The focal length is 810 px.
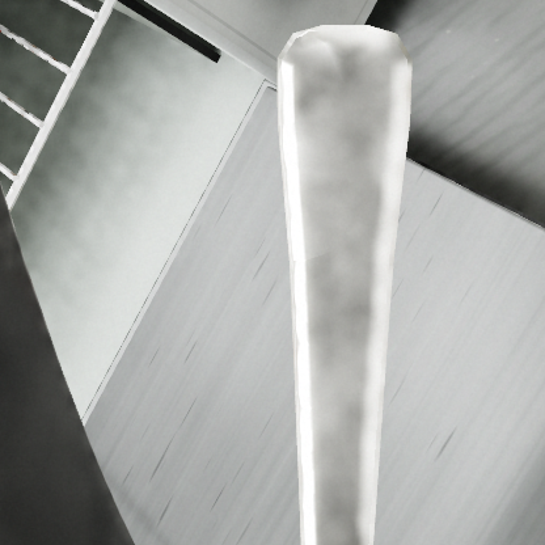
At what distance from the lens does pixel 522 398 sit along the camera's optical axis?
0.19 meters

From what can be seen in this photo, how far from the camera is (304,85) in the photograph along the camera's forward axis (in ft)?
0.34

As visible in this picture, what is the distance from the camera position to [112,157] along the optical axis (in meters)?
0.31

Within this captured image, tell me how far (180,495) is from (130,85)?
0.491 feet

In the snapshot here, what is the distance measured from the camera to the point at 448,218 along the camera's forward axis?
0.22 meters

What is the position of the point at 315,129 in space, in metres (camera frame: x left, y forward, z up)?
(-0.005, 0.105, 0.018)

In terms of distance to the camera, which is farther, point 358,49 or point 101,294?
point 101,294

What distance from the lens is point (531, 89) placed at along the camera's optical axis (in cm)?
26.7

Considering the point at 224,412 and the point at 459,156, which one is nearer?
the point at 224,412

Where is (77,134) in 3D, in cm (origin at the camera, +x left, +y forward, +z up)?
(7.4, 31.8, 5.3)

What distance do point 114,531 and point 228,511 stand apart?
0.744ft

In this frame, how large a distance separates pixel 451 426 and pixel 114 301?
0.14m

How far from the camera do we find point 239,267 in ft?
0.86

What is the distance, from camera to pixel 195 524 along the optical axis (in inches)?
9.85

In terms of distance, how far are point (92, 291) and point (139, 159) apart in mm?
51

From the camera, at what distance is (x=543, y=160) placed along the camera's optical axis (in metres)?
0.26

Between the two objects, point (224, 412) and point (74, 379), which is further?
point (74, 379)
